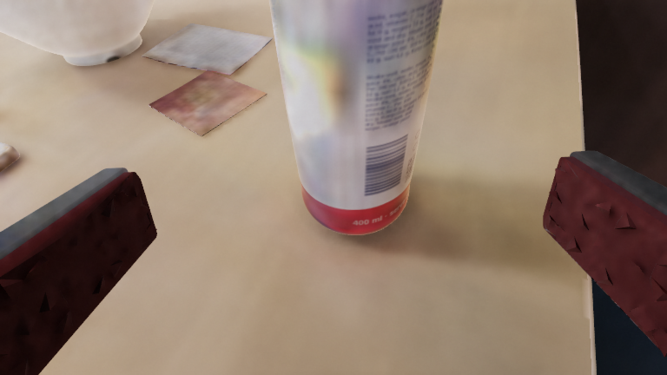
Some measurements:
### how far is it the light grey square seen at (202, 42) to the bottle seen at (379, 70)
323 mm

### how far is it the point at (339, 200) to the reddish-brown square seen at (191, 100)
199 mm

### how far is it the point at (1, 313) to the point at (49, 292)
7 mm

### how far is it the point at (599, 157) to the point at (103, 231)
93 mm

### how far is it the point at (306, 95) to the point at (372, 33)
34 mm

### Can you tell how far the point at (306, 95) is from the camera?
126 mm

### Hey, which is nearer the camera, the reddish-brown square seen at (191, 100) or the light grey square seen at (202, 42)?
The reddish-brown square

